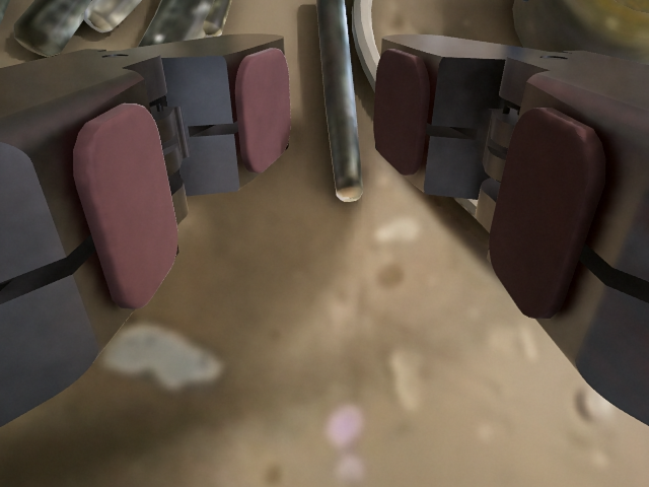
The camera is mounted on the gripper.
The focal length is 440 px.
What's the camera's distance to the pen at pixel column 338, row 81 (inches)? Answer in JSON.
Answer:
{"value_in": 6.5}
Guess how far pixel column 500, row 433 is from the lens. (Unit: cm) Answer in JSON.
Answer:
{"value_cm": 14.2}
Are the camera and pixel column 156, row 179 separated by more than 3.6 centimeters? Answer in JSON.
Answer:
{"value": true}
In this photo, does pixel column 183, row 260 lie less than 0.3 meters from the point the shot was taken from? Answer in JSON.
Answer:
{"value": true}
